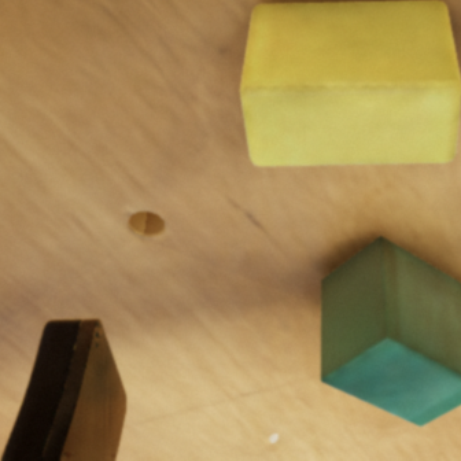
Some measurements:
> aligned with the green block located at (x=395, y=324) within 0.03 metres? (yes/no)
No.
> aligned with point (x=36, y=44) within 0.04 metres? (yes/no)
No.
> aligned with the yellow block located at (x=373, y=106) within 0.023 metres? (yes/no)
Yes.
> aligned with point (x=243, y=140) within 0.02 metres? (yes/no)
No.
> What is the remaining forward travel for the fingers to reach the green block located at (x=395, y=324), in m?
About 0.040 metres.
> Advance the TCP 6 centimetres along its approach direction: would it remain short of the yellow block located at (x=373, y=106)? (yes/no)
No.
